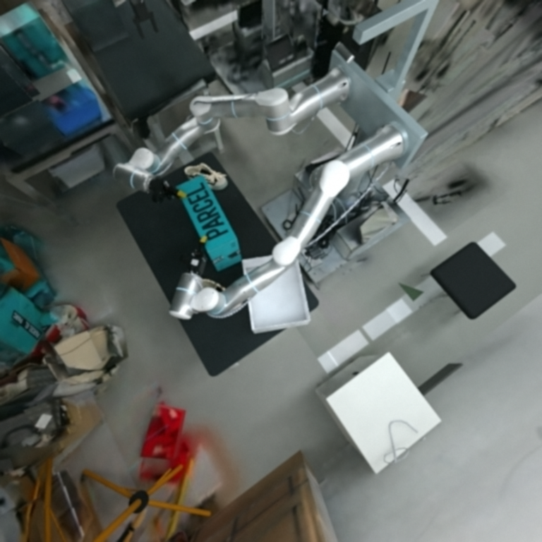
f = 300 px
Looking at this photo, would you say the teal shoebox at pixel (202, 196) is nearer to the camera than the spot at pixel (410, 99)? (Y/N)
Y.
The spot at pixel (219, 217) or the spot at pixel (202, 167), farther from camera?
The spot at pixel (202, 167).
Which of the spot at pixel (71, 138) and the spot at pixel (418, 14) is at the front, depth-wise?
The spot at pixel (418, 14).
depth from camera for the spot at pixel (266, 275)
1.32 metres.
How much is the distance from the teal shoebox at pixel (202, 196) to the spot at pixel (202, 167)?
0.43 metres.
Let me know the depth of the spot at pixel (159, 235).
1.78 metres.
